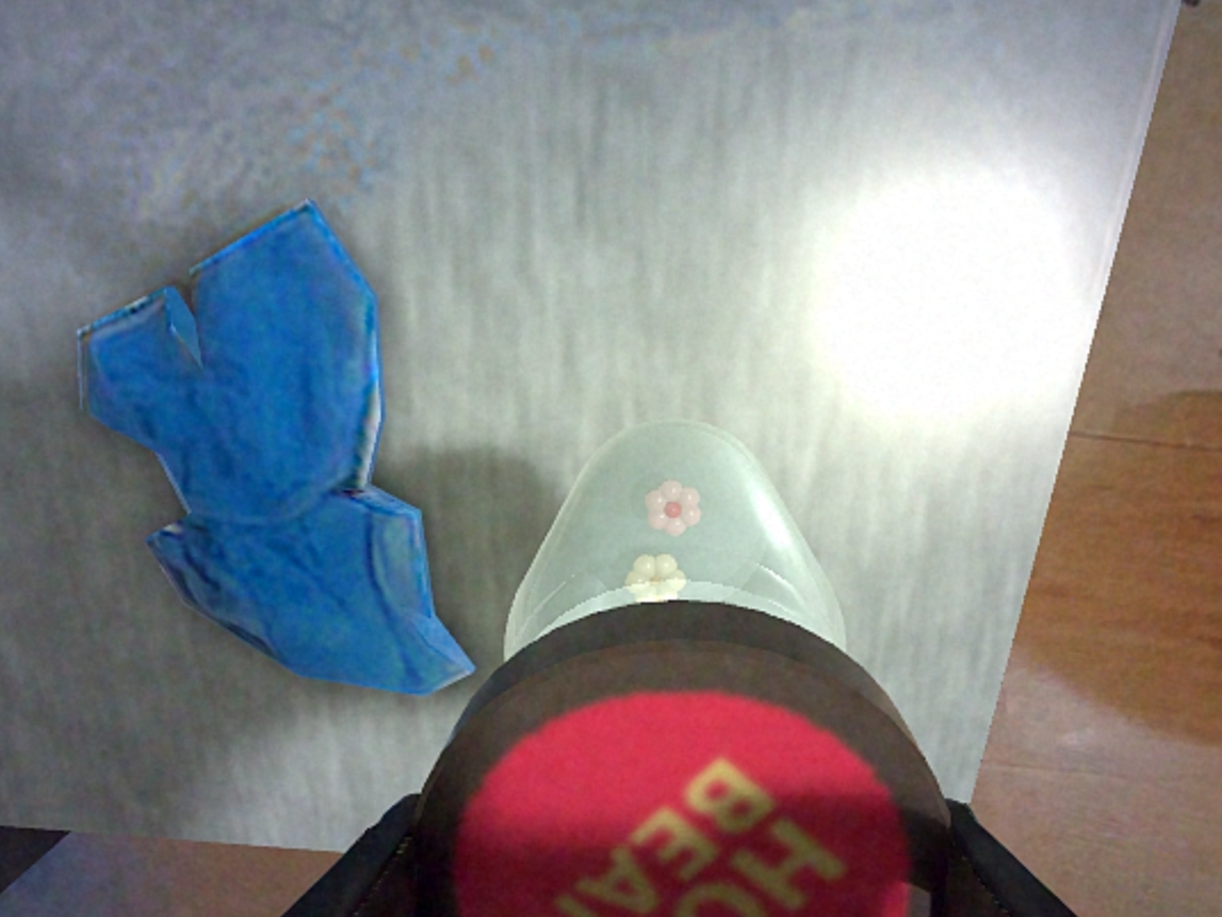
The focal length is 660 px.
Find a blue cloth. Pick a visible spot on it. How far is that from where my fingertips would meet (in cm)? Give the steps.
Where the fingertips would meet: at (680, 827), depth ≈ 9.4 cm
Blue cloth: at (286, 468), depth ≈ 21.3 cm
Ahead = object depth - fingertip depth = 21.3 - 9.4 = 11.9 cm
Right of the fingertips ≈ -12.6 cm
Down from the fingertips ≈ -5.5 cm
Distance = √(ahead² + right² + down²) = √(11.9² + (-12.6)² + (-5.5)²) = 18.2 cm
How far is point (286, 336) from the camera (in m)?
0.201
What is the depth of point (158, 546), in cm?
22.2
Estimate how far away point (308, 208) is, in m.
0.197
